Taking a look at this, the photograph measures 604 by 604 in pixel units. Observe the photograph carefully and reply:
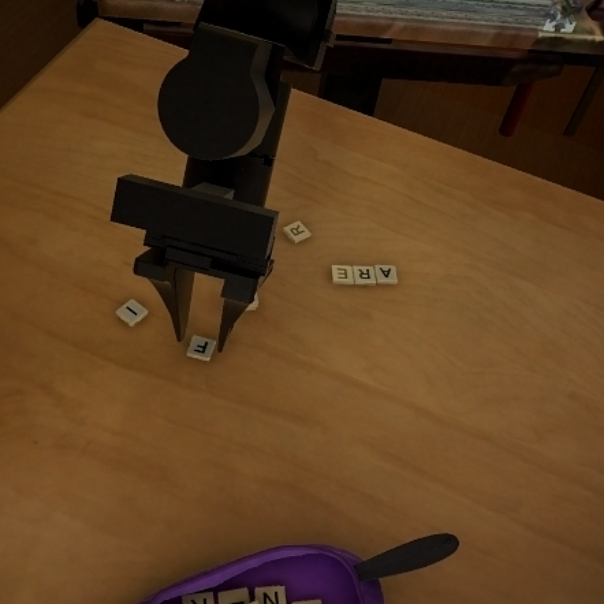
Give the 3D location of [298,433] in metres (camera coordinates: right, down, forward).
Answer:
(-0.003, 0.098, 0.599)

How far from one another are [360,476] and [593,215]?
1.265 ft

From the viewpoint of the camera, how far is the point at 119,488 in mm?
553

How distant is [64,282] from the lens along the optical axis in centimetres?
65.4

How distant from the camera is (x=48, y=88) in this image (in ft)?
2.614

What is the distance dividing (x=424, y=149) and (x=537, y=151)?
132.2 cm

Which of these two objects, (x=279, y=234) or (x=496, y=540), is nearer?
(x=496, y=540)

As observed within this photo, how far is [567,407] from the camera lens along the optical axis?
648mm

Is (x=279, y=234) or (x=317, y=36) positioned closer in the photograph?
(x=317, y=36)

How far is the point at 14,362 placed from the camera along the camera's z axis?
0.602 meters

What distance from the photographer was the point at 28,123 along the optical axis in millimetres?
762

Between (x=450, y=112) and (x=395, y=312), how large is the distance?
59.53 inches

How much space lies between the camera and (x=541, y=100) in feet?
7.120

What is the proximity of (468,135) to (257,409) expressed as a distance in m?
1.575

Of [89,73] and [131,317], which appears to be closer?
[131,317]

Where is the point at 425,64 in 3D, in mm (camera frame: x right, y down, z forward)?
(154, -295, 1011)

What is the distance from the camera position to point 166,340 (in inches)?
24.93
